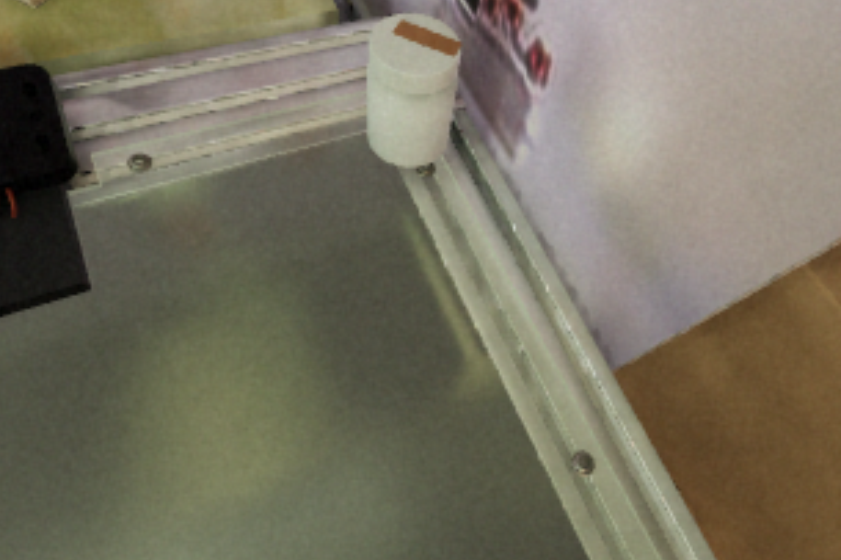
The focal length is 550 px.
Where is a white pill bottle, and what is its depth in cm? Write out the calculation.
Position in the image: (414, 125)
Edges: (366, 112), (449, 125)
Size in pixels = sqrt((449 - 366)^2 + (125 - 112)^2) = 84 px
Real size ≈ 4.5 cm
Distance = focal length * real size / size in pixels = 550 * 4.5 / 84 = 29.5 cm
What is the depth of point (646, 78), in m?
0.218
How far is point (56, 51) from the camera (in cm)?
31.5
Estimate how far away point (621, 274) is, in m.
0.276
